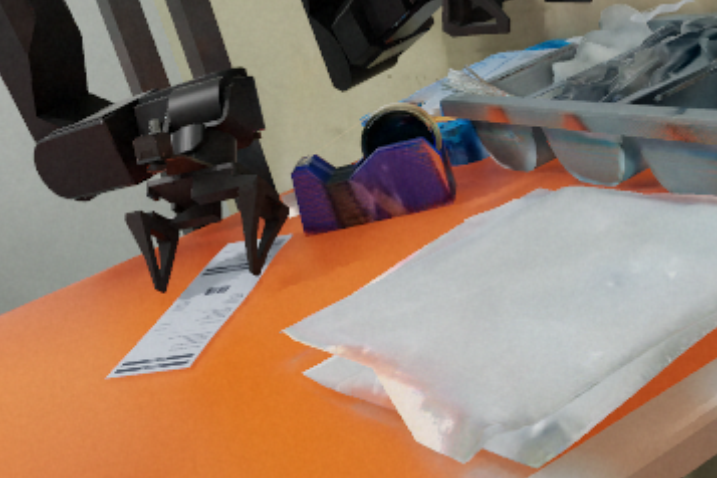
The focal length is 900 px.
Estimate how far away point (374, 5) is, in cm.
113.2
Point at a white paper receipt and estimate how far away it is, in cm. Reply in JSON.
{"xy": [179, 340], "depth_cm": 77.7}
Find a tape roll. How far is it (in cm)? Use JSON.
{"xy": [380, 125], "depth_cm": 90.9}
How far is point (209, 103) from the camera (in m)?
0.874
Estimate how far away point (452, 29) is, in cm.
91.1
